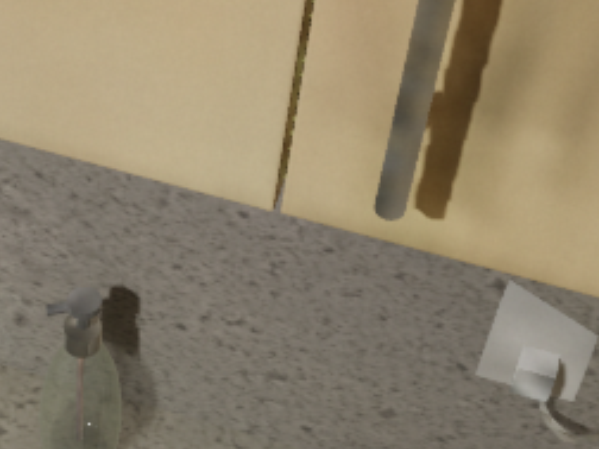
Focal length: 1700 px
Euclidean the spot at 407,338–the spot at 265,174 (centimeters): 53.1
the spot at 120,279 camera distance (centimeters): 122.3
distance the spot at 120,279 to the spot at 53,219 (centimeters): 6.8
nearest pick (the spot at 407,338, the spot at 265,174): spot at 265,174
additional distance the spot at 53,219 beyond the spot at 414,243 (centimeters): 50.9
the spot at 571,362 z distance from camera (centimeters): 116.4
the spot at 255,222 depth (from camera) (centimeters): 114.2
